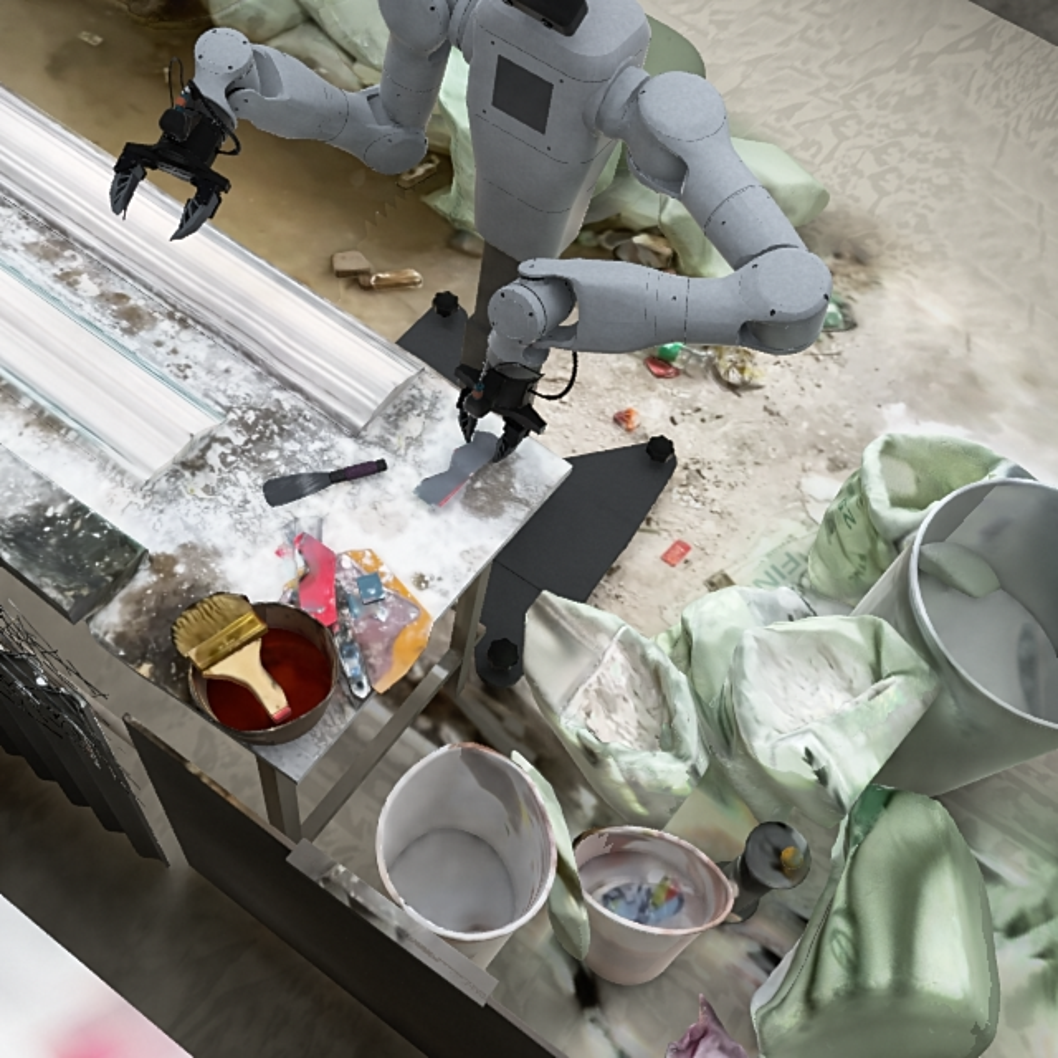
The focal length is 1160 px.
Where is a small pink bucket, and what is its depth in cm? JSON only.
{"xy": [667, 910], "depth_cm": 198.0}
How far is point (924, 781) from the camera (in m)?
2.224
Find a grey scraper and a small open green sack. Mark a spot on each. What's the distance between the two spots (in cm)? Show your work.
Grey scraper: pixel (468, 453), depth: about 164.6 cm
Small open green sack: pixel (619, 738), depth: about 192.3 cm
Difference across the image: about 51.2 cm
Depth difference = 192.3 - 164.6 = 27.7 cm
Distance = sqrt(difference across the image^2 + depth difference^2) = sqrt(51.2^2 + 27.7^2) = 58.2 cm
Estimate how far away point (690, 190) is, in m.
1.466
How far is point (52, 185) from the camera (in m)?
1.782
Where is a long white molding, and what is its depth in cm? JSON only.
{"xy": [161, 424], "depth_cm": 159.8}
